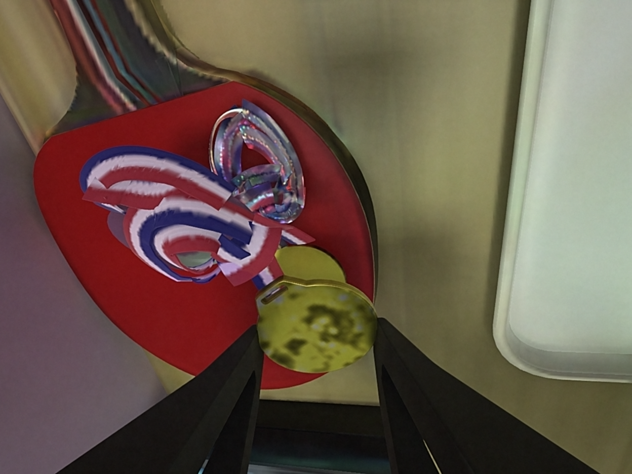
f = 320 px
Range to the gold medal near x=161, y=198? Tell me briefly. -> 7.6 cm.
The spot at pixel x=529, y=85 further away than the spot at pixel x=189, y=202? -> yes
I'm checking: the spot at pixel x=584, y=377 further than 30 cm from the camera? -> no
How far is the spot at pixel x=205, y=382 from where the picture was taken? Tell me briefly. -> 7.2 cm or so.
